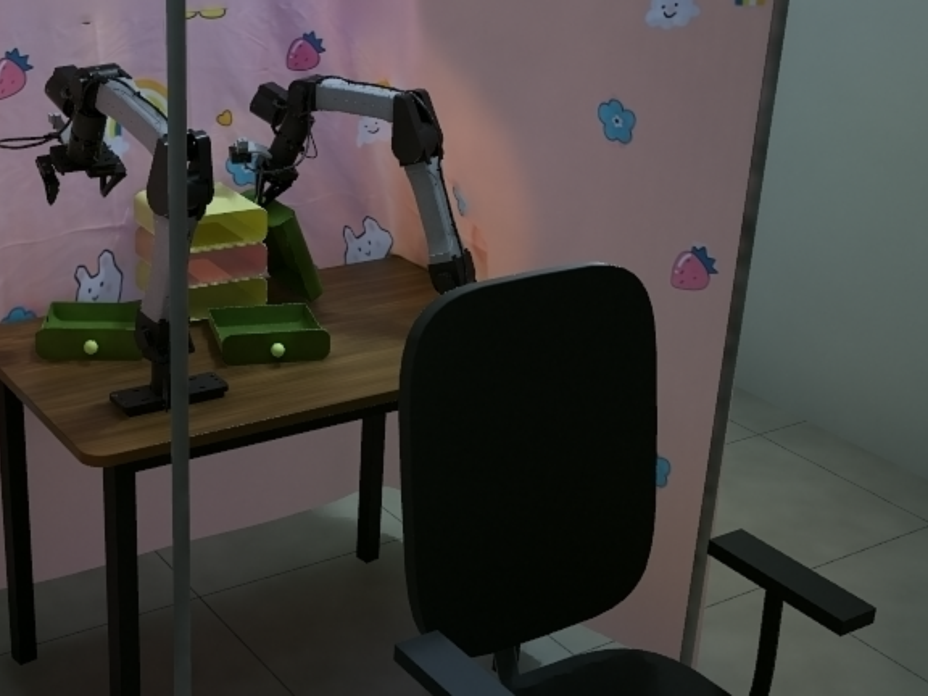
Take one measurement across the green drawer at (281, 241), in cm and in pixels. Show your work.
True span ≈ 21.0 cm
Edge pixels: (267, 204), (301, 296)
Apparent span = sqrt((301 - 267)^2 + (296 - 204)^2) = 98 px
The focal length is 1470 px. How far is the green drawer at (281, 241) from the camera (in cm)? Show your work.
Distance = focal length * true span / apparent span = 1470 * 21.0 / 98 = 315.0 cm
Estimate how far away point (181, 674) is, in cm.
212.9
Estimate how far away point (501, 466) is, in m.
2.109
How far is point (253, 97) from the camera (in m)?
2.896
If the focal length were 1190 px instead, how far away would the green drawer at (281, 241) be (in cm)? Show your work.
Distance = focal length * true span / apparent span = 1190 * 21.0 / 98 = 255.0 cm
